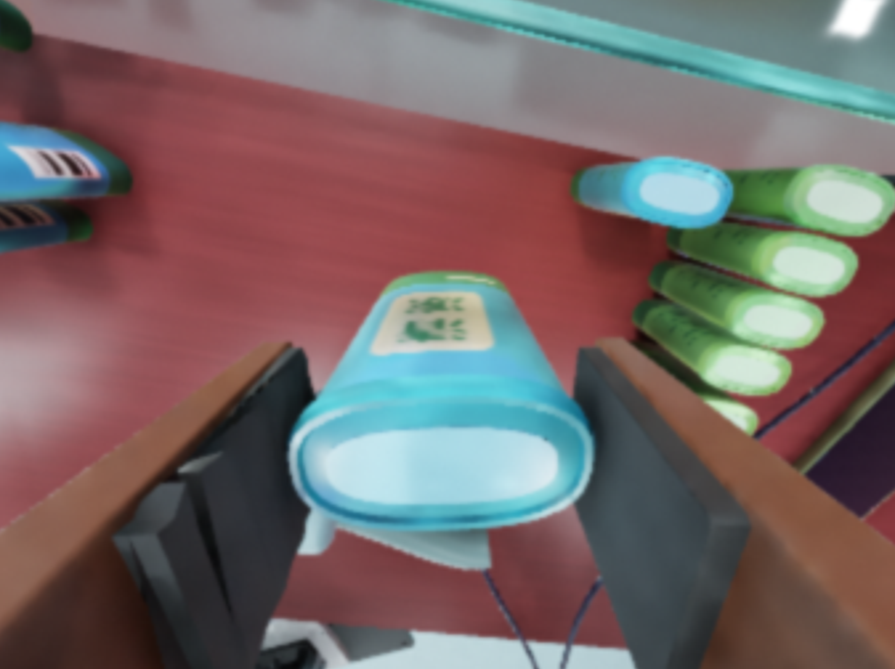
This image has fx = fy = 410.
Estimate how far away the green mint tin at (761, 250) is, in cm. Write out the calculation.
Real span ≈ 2.1 cm
Endpoints: (757, 278), (765, 228)
Apparent span = √((765 - 757)² + (278 - 228)²) = 51 px
Distance from the camera = focal length · real span / apparent span = 410 · 2.1 / 51 = 16.9 cm
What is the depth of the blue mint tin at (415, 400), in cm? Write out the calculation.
Real span ≈ 3.3 cm
Endpoints: (316, 400), (573, 400)
Apparent span = 573 - 316 = 257 px
Distance from the camera = focal length · real span / apparent span = 410 · 3.3 / 257 = 5.3 cm
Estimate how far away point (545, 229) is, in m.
0.227
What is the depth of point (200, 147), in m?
0.208
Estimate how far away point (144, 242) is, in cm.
22.6
